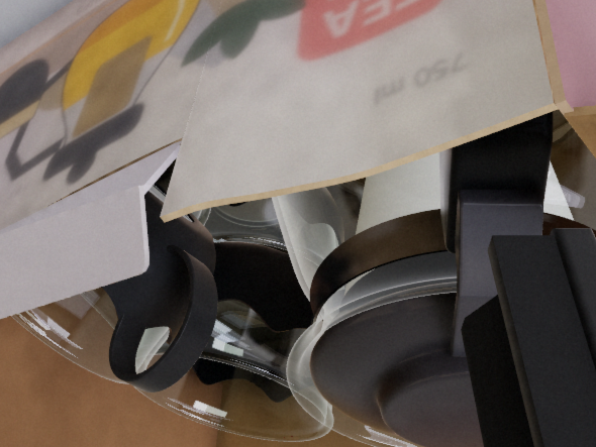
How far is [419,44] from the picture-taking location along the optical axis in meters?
0.162

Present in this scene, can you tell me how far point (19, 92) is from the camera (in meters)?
0.271

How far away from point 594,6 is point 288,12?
2.58 inches

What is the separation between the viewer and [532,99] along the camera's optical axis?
13.9 centimetres

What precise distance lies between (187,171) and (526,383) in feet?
0.303

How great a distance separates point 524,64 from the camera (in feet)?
0.472

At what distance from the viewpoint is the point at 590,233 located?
0.109 metres

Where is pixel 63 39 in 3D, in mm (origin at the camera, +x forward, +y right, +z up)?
(271, -75, 58)

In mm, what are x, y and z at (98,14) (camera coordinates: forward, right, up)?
(264, -62, 65)

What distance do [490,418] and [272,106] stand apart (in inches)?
3.23

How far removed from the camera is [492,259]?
0.109 metres

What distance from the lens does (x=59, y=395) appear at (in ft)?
0.981

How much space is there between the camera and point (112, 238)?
16.7 centimetres

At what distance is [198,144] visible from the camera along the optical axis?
0.177 meters

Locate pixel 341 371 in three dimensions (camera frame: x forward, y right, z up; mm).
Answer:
(224, 11, -36)
